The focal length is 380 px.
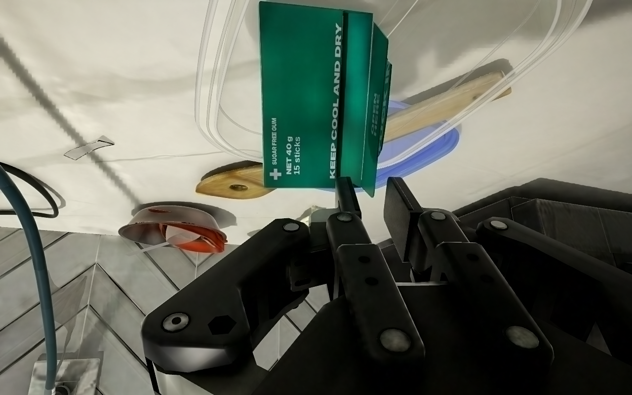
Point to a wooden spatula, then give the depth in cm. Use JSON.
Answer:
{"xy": [256, 187], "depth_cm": 38.1}

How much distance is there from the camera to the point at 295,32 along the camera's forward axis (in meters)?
0.18

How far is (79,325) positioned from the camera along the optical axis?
1.783 feet

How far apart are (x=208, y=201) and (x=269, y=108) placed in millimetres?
296

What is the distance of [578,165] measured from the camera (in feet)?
1.26

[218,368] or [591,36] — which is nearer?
[218,368]

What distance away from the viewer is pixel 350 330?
0.08m

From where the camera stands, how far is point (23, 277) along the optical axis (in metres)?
0.53

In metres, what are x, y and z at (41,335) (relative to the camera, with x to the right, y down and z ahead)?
(-0.381, 0.192, 0.522)

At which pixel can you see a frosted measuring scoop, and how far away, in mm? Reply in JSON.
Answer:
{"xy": [181, 237], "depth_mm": 526}

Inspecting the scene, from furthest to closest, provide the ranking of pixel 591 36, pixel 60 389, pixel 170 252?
pixel 170 252
pixel 60 389
pixel 591 36

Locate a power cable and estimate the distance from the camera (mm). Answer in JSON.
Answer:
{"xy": [61, 301], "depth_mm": 502}

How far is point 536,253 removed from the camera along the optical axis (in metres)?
0.11

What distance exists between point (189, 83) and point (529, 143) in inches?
11.44

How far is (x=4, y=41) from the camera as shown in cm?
20.9

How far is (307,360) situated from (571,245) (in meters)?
0.41

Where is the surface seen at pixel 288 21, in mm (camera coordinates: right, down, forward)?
(-13, -84, 178)

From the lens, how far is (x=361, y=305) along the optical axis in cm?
8.1

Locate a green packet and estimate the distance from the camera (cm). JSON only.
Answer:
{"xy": [319, 137], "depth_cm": 19.9}

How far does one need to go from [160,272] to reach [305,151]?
1.644 feet

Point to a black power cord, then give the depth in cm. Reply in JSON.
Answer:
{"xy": [16, 171], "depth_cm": 36.0}
